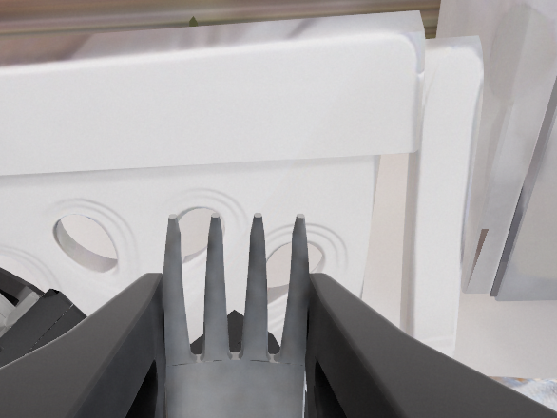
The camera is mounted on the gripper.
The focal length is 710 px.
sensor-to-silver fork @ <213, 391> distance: 0.120 meters
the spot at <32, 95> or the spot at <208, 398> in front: The spot at <208, 398>
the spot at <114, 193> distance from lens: 0.404 meters
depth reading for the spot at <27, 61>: 0.355 meters
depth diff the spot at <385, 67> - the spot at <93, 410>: 0.289 meters
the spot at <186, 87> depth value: 0.356 meters
